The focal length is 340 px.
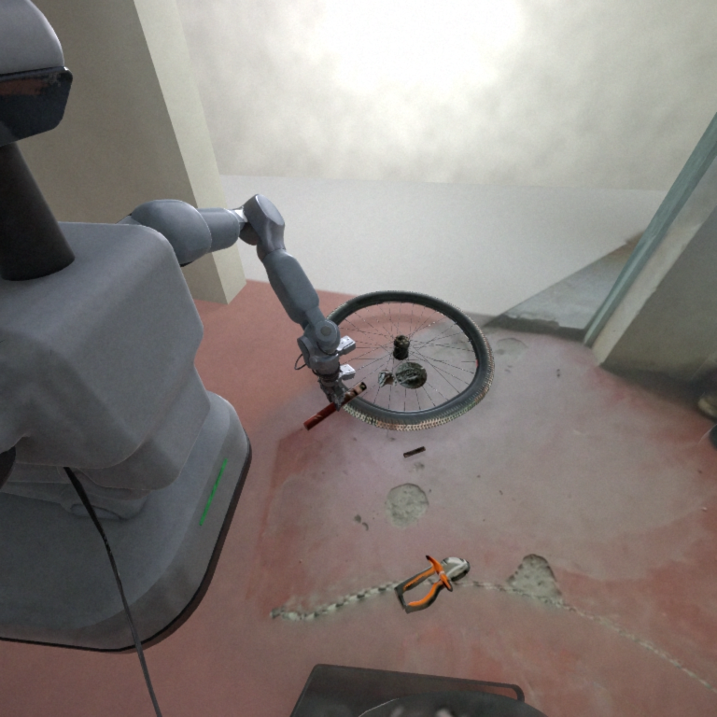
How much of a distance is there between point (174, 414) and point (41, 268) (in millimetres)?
276

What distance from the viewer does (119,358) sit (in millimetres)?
412

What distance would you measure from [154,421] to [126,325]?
15.1cm

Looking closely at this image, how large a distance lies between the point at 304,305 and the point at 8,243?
52.9 cm

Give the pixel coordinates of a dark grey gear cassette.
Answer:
[412, 373]

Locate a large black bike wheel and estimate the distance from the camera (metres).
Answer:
(403, 420), 1.145 metres

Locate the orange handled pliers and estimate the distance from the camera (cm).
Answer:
(448,564), 86.9 cm

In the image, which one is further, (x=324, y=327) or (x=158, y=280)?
(x=324, y=327)

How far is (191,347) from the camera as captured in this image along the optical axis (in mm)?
573

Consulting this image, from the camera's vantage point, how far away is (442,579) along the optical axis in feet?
2.749

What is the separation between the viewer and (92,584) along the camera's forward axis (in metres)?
0.625

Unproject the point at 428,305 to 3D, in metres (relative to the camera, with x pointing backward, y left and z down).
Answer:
(-1.564, -0.323, -0.242)

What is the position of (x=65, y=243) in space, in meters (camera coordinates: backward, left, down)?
(-0.392, 0.336, -0.132)

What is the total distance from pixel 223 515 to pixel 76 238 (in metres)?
0.695

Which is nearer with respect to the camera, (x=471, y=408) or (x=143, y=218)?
(x=143, y=218)

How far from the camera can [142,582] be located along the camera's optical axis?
63.9cm

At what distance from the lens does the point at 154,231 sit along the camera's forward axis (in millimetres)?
489

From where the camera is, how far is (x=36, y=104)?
29.9cm

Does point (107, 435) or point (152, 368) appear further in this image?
point (152, 368)

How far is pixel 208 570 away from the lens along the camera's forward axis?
0.791 meters
